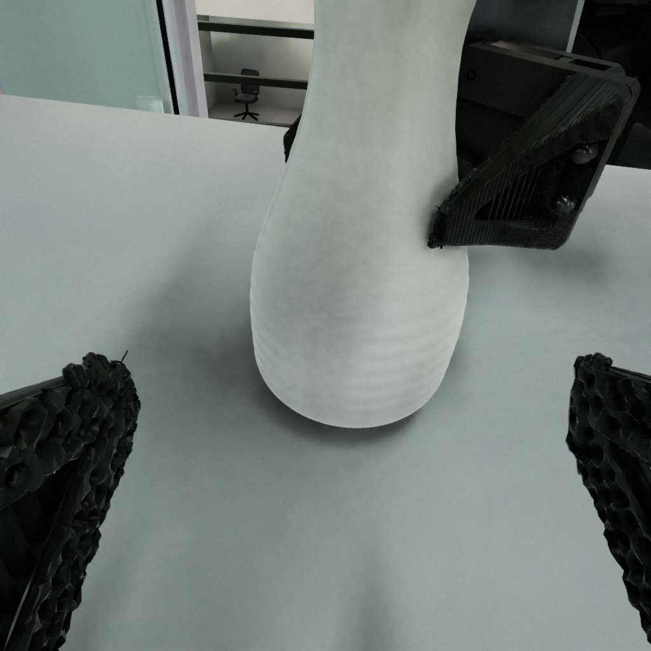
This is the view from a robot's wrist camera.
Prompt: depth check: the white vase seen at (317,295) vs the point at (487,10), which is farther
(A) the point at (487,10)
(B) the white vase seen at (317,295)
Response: A

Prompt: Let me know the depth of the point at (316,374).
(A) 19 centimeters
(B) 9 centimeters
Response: A

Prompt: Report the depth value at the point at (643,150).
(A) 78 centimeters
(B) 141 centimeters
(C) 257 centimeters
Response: B

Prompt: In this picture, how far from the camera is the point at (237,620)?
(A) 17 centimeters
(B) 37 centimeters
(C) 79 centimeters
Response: A

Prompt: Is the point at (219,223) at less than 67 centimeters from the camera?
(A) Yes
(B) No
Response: A

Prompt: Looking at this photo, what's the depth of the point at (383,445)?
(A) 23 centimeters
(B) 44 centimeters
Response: A

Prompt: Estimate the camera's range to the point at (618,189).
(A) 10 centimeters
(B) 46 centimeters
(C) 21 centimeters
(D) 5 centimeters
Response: B

